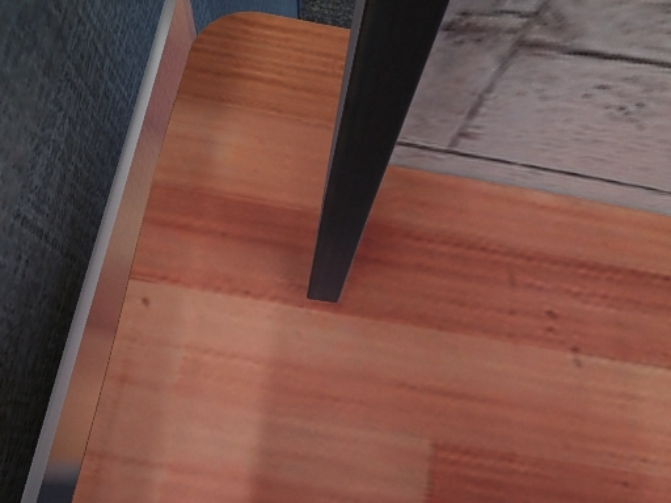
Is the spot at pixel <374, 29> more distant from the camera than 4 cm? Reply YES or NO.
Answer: YES
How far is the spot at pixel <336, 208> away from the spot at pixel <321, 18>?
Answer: Roughly 77.5 cm.
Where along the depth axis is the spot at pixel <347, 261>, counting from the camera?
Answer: Close to 13.8 cm.
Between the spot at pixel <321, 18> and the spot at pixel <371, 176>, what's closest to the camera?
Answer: Should be the spot at pixel <371, 176>.
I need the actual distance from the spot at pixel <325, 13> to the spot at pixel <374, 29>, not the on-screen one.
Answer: About 81.7 cm.
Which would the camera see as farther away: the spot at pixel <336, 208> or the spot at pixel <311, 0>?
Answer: The spot at pixel <311, 0> is further.
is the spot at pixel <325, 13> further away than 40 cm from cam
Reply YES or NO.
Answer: YES
